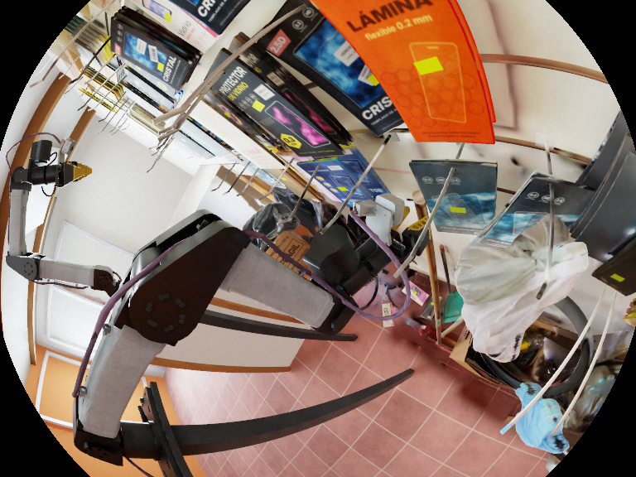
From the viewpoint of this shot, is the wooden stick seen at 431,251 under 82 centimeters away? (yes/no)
Yes

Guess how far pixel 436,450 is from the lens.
85.1 centimeters

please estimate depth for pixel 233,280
19.7 centimeters

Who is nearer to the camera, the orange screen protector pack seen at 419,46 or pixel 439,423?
The orange screen protector pack seen at 419,46

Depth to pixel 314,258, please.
30.5 centimeters

